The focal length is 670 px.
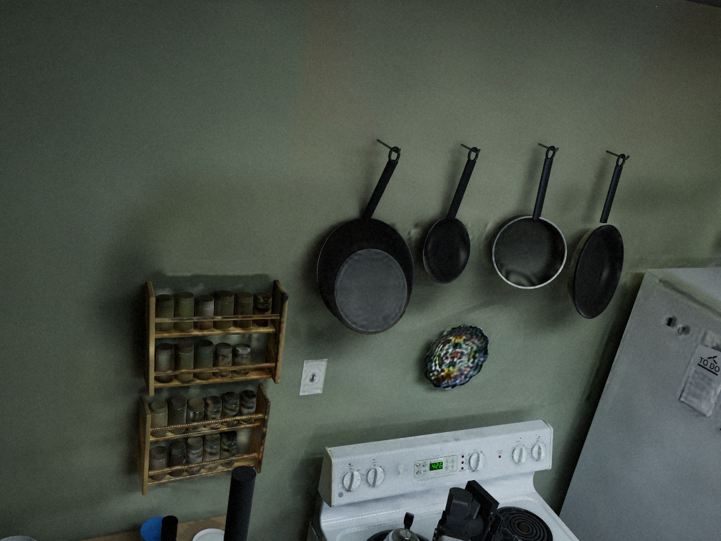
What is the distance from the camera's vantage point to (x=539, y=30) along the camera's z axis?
65.99 inches

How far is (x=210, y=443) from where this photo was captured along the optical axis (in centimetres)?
174.5

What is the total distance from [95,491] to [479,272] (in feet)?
3.875

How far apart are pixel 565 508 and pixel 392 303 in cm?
124.3

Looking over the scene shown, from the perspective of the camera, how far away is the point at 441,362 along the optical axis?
2.000 m

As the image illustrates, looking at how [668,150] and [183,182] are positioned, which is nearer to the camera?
[183,182]

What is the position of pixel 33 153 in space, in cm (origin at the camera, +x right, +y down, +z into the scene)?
(-65.1, -23.3, 134.2)

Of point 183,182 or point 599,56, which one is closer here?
point 183,182

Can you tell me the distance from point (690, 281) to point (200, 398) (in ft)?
4.815

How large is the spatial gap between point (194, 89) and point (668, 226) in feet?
5.093

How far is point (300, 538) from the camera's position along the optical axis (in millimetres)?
2097

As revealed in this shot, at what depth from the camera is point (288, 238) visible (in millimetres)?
1644

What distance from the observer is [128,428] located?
169.1 cm

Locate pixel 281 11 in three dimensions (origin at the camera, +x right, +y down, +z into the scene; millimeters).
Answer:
(-165, -543, 1415)

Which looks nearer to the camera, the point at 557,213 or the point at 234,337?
the point at 234,337

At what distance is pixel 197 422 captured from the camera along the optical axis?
167.0 cm

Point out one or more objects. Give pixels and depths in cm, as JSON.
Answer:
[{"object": "decorative plate", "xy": [454, 364], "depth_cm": 202.5}, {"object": "large hanging frying pan", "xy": [374, 265], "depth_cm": 166.3}]

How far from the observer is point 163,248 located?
1530 millimetres
